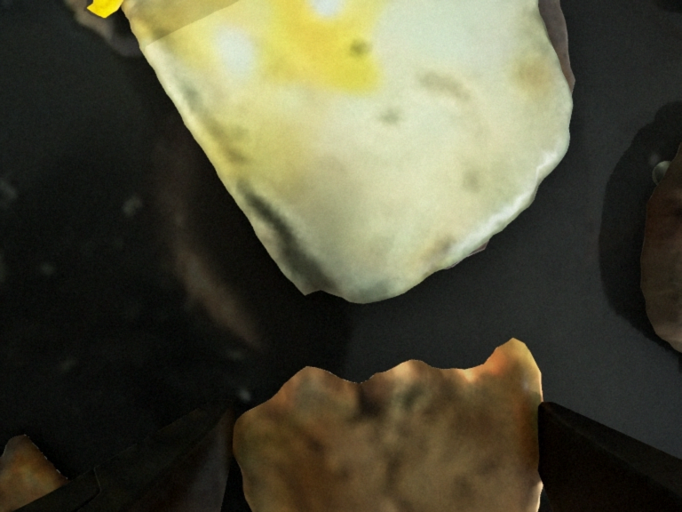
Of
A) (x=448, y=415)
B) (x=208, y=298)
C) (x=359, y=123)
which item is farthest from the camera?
(x=208, y=298)

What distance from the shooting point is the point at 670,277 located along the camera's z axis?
134mm

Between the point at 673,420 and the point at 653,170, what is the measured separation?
73 mm

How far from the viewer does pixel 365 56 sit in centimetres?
12.8

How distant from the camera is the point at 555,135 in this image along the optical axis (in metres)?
0.130

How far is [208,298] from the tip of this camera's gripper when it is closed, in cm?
6.7

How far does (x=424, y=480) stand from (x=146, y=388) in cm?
8.8

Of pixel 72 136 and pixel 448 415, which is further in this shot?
pixel 72 136

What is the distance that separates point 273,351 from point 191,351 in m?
0.024

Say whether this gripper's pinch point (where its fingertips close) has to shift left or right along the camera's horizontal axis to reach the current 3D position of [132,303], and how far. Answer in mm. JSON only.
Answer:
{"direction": "left", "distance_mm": 69}

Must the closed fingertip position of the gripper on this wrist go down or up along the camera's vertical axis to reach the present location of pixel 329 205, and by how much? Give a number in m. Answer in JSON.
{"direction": "up", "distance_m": 0.049}

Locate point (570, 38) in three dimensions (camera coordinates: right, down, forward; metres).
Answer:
(0.067, -0.063, 0.146)

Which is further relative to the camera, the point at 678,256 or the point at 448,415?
the point at 678,256

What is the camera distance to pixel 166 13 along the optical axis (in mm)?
134

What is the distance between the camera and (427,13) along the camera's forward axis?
128 mm

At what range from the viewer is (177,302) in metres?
0.148

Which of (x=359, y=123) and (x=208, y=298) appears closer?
(x=359, y=123)

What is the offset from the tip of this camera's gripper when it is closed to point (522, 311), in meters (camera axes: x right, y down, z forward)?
(0.045, -0.019, 0.041)

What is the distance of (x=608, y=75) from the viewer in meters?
0.147

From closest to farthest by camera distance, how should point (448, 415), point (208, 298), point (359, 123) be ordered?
point (448, 415) → point (359, 123) → point (208, 298)

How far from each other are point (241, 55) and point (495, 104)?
0.066m

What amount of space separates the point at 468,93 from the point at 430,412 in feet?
0.258

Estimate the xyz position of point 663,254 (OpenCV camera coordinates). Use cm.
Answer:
(8.7, 0.0, 13.5)

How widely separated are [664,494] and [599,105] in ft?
0.376

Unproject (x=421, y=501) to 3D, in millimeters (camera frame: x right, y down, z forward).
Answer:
(16, 49, 101)

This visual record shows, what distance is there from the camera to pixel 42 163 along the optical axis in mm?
147

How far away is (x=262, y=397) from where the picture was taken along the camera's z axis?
0.486 ft
